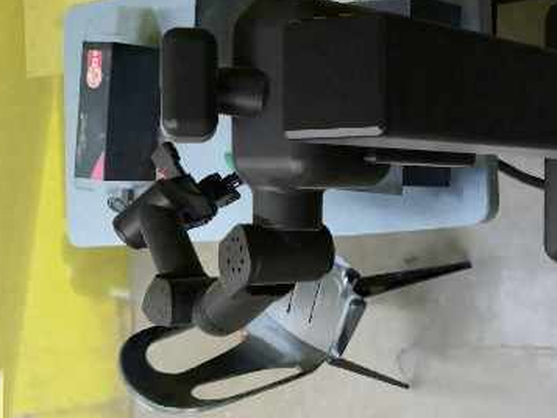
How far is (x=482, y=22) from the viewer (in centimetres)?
213.5

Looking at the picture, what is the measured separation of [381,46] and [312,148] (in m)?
0.243

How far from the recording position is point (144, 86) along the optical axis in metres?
2.614

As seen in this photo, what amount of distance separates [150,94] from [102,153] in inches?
7.10

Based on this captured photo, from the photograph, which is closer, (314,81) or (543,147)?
(314,81)

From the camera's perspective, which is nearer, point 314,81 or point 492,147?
point 314,81

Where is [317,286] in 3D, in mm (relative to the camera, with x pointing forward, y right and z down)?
(2703, 90, 178)

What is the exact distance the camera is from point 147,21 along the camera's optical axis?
2.685 m

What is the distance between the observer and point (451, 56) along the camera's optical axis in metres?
1.468

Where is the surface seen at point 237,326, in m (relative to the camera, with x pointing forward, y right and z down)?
(1.826, -0.063, 0.183)

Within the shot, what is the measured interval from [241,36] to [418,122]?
0.346m

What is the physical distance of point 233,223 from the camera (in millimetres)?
2524

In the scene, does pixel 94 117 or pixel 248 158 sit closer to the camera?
pixel 248 158

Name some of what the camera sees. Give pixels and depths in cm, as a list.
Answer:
- chair (340,315): 265.7 cm

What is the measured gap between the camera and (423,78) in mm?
1419

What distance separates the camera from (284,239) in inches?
64.58

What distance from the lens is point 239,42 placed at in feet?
5.394

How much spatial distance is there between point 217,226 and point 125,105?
330 mm
